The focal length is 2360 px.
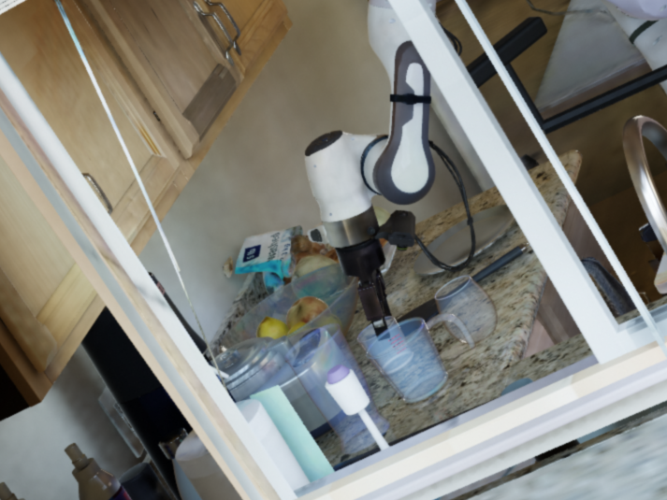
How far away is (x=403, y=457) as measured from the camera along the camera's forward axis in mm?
2981

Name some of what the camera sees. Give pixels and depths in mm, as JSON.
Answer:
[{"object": "clear measuring jug", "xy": [422, 376], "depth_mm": 3761}]

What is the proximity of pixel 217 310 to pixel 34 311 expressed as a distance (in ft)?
4.035

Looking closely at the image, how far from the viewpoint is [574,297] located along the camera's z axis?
285.2cm

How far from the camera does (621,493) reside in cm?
301.9

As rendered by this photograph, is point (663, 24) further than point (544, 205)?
Yes

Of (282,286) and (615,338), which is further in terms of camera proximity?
(282,286)

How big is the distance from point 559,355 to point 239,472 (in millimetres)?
772

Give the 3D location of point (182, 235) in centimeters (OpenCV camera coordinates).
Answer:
(-28.2, -2.6, 442.9)

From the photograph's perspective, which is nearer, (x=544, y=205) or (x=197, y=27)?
(x=544, y=205)

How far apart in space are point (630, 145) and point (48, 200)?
0.727 m

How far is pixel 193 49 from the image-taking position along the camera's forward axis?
13.154 feet

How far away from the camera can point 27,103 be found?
2.947m

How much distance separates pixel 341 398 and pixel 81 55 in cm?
57.2

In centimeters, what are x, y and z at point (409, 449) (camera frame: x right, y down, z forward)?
(9.6, 25.3, 299.5)

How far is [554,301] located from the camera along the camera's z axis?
4.097m

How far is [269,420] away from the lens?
10.575ft

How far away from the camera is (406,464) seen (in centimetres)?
297.6
